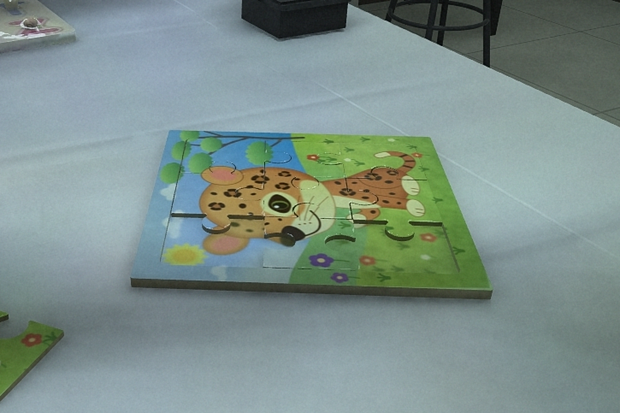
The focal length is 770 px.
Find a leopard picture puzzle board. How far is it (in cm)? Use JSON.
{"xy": [395, 270], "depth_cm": 31.8}
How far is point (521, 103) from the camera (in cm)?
47.8
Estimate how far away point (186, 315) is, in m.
0.30
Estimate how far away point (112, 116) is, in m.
0.46
